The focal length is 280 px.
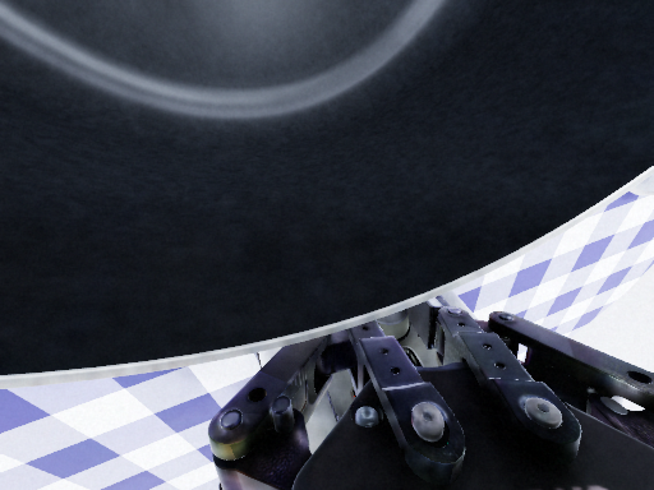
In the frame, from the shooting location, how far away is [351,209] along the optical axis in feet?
0.257

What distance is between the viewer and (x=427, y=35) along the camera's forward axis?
12.3cm

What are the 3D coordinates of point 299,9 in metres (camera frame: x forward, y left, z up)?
(0.108, 0.010, 0.090)

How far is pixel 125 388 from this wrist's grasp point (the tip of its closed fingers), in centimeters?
18.5

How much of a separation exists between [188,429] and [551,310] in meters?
0.434

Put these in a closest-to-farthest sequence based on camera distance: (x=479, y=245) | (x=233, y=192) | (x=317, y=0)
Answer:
1. (x=479, y=245)
2. (x=233, y=192)
3. (x=317, y=0)

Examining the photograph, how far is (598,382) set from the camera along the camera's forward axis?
3.36 inches

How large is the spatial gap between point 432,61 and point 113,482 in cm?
39.3

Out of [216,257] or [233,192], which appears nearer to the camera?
[216,257]

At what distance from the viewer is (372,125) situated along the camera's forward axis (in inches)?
4.55

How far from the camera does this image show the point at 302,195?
0.086m

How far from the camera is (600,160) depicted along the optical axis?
6.3cm

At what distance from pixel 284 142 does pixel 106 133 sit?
0.200 ft

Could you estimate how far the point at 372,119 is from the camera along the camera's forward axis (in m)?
0.119

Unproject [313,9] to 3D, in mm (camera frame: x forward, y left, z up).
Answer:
(110, 5, 91)

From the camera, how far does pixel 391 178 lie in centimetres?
8.7

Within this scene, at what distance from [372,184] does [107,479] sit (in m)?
0.339

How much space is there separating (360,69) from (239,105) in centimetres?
5.5

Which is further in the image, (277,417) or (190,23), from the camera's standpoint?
(190,23)

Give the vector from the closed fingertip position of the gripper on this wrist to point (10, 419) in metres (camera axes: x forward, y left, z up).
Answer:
(0.009, 0.227, -0.078)

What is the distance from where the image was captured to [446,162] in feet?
0.274

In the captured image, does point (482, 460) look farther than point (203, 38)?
No

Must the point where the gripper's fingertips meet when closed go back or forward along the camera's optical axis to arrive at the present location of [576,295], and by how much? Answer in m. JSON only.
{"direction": "forward", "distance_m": 0.203}

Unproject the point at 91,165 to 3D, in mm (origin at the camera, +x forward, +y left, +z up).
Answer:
(77, 64, 22)

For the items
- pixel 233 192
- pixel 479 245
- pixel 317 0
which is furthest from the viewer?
pixel 317 0

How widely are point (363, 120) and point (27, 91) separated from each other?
0.369 feet

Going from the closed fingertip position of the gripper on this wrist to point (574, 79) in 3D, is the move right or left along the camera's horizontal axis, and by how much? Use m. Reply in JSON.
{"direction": "right", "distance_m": 0.034}
